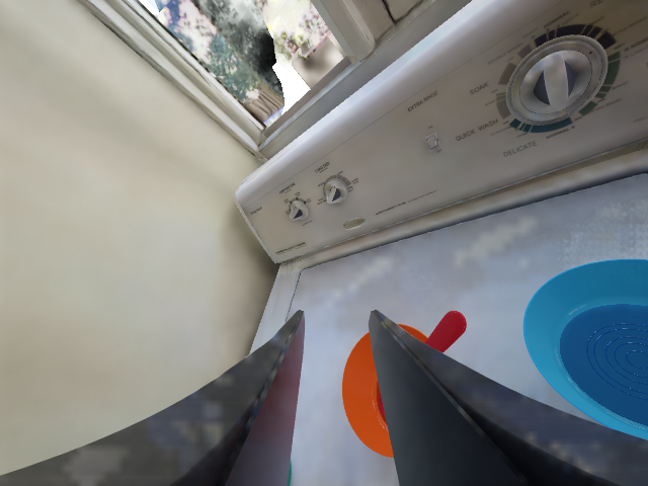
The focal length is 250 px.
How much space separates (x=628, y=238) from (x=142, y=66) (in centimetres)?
86.0

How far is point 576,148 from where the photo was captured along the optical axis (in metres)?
0.271

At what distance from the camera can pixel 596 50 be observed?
0.233 m

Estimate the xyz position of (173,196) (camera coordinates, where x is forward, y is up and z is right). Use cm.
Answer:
(54.9, 9.9, -32.4)

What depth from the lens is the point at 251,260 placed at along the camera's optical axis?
64.9 centimetres

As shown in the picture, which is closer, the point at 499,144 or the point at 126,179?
the point at 499,144

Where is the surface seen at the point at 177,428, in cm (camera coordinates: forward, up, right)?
(3.5, -2.5, -2.0)

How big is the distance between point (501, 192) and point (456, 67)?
0.163 metres

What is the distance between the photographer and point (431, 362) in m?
0.059

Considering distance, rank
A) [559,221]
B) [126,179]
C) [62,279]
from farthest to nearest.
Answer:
[126,179]
[62,279]
[559,221]

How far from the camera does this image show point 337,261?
496 millimetres

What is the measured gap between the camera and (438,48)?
29.0 centimetres

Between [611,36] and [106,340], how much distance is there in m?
0.721

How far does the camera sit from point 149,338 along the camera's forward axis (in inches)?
17.91

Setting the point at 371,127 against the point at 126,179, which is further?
the point at 126,179

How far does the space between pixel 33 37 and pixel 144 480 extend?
0.752 m

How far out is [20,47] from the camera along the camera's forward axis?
1.411 feet
